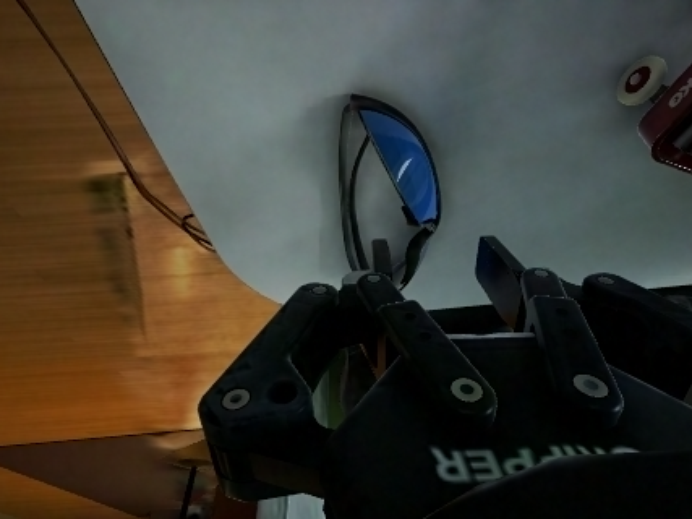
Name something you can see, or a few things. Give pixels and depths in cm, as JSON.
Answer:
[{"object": "sunglasses", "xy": [405, 172], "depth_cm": 17.0}]

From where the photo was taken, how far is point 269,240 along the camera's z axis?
0.794ft

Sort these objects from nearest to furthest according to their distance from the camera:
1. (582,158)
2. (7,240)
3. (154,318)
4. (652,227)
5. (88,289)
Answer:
(582,158)
(652,227)
(7,240)
(88,289)
(154,318)

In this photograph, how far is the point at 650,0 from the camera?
0.147m

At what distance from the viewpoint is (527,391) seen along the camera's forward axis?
78mm

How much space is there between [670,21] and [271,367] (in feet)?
0.711

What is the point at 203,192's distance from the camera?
21.3 centimetres

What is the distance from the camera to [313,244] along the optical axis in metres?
0.245

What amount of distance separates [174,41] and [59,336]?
1924mm

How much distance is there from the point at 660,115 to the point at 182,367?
204.8cm

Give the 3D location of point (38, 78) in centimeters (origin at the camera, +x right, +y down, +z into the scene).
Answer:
(-70.5, -41.5, 86.3)

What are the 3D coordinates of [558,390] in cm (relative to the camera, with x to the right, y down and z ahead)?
(4.3, 2.7, 7.1)

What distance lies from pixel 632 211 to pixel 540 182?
0.076m

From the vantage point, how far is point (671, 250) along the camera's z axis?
0.257 m

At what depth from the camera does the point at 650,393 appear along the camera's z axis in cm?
7.6

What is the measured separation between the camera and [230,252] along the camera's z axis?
249 mm

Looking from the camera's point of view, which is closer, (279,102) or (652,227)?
(279,102)

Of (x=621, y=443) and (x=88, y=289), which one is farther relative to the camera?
(x=88, y=289)
